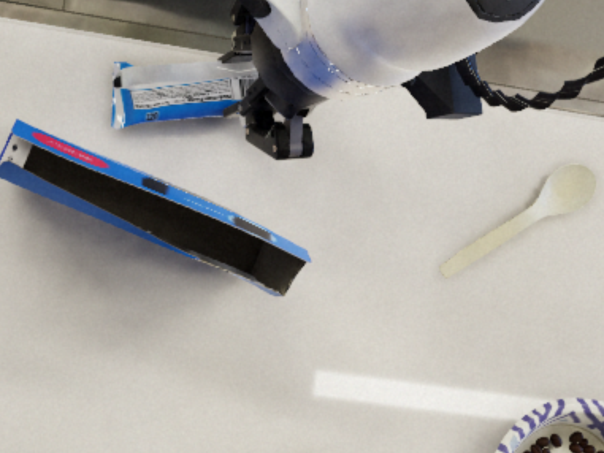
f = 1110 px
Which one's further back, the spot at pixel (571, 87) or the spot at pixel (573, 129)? the spot at pixel (573, 129)
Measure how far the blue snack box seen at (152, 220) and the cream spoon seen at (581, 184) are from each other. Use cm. 34.6 centimetres
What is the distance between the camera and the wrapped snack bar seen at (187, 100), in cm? 82.4 centimetres
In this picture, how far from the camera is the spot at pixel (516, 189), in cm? 90.3 centimetres
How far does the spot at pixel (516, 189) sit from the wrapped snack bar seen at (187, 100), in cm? 27.6 centimetres
